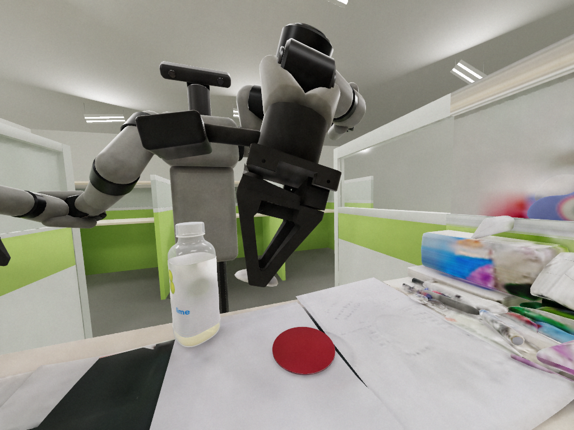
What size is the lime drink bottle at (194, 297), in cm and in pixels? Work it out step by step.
Actual size ≈ 15.5 cm
Edge pixels: (190, 236), (198, 344)
Size in pixels = √((198 - 190)² + (344 - 236)²) = 108 px
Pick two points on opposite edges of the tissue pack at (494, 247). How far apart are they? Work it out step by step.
Actual size ≈ 14.9 cm
Edge pixels: (482, 285), (505, 215)
Size in pixels = √((505 - 482)² + (285 - 215)²) = 74 px
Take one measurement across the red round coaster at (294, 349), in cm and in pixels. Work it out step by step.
Actual size ≈ 8.6 cm
Edge pixels: (272, 351), (335, 351)
Size in pixels = 335 - 272 = 63 px
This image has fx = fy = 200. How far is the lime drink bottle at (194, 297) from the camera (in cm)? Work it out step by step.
Distance = focal length × actual size / size in pixels = 200 × 15.5 / 108 = 28.7 cm
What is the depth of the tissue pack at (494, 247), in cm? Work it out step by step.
Distance = focal length × actual size / size in pixels = 200 × 14.9 / 74 = 40.3 cm
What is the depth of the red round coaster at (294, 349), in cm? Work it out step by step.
Distance = focal length × actual size / size in pixels = 200 × 8.6 / 63 = 27.3 cm
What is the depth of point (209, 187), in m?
0.557
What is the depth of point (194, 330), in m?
0.279
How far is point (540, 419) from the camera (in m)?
0.185
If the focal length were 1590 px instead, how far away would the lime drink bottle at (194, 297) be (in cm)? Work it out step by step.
Distance = focal length × actual size / size in pixels = 1590 × 15.5 / 108 = 228.2 cm
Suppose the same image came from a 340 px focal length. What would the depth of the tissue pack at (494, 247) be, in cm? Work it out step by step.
Distance = focal length × actual size / size in pixels = 340 × 14.9 / 74 = 68.5 cm
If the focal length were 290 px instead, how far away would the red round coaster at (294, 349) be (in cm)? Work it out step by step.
Distance = focal length × actual size / size in pixels = 290 × 8.6 / 63 = 39.6 cm
